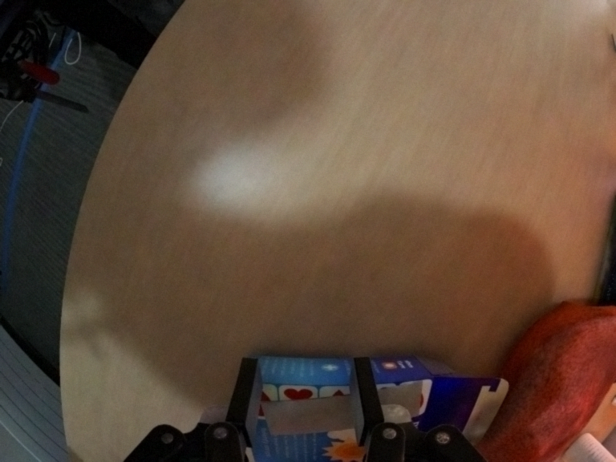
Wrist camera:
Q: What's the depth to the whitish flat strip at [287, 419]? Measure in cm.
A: 12.4 cm
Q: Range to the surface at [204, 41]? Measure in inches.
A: 5.1 in
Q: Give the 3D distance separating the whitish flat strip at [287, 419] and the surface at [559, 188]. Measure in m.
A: 0.231 m
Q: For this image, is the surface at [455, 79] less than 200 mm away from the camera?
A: Yes
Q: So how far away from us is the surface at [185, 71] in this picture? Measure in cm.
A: 13.2 cm
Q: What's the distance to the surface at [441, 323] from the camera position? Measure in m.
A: 0.153 m
